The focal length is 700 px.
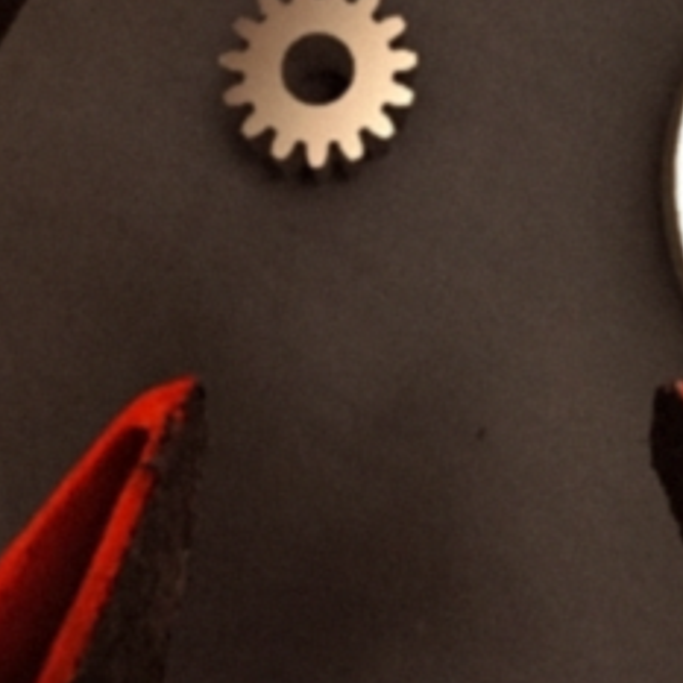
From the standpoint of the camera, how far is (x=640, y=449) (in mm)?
172

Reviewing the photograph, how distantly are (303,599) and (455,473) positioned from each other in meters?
0.047

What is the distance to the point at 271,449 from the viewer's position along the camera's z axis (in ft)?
0.572

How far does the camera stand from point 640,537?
0.571 ft

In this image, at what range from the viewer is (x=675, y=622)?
6.92 inches

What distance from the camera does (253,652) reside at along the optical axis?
0.588 feet

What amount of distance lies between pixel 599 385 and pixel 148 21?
143 mm

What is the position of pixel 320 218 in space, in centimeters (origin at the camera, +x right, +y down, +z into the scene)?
(-0.5, -3.2, 16.8)

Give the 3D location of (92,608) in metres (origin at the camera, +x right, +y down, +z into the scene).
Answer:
(-0.021, 0.022, 0.063)

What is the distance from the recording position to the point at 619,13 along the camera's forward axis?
6.35 inches

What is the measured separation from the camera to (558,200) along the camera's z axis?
16.6cm

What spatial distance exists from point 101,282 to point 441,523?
0.331ft

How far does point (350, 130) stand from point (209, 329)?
6.1 centimetres

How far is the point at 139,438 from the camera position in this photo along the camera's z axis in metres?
0.087

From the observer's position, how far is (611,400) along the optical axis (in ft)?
0.561

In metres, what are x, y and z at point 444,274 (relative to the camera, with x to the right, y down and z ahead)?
(0.025, -0.018, 0.169)
